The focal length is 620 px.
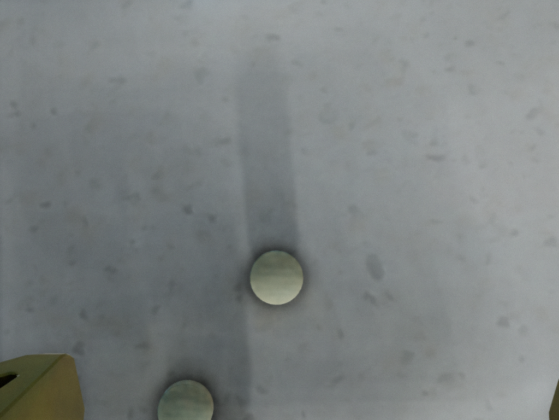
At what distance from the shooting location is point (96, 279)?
5.15 inches

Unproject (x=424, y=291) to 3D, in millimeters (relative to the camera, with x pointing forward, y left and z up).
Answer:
(132, -31, -17)

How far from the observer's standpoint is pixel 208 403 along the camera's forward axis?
0.407 feet

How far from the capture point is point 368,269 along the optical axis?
0.433 ft

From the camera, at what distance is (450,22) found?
0.443 ft

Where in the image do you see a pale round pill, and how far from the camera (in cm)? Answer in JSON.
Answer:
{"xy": [281, 273], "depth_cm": 12.6}

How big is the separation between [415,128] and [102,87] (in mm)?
67

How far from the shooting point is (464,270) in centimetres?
13.2

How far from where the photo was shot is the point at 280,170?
0.133 metres

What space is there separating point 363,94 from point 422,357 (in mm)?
57

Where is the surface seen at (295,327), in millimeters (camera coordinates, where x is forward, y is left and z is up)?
(131, -3, -25)

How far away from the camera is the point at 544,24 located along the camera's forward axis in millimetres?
135

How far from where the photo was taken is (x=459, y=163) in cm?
13.4

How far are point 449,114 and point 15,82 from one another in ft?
0.304
